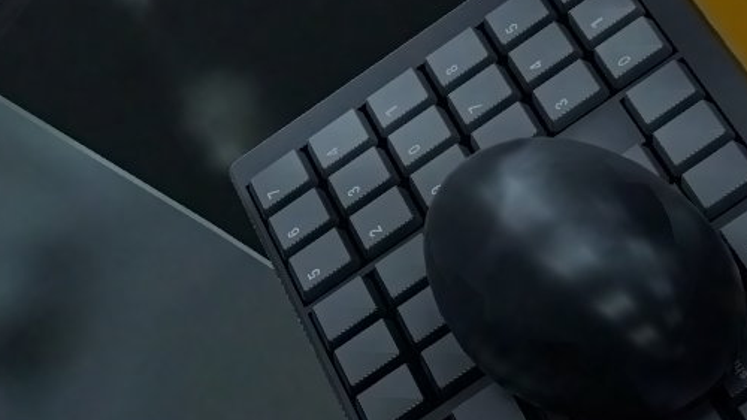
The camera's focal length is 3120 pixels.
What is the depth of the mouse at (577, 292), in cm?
72.1
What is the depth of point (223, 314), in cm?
94.4
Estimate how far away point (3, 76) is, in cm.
118.5
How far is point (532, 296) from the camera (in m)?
0.70
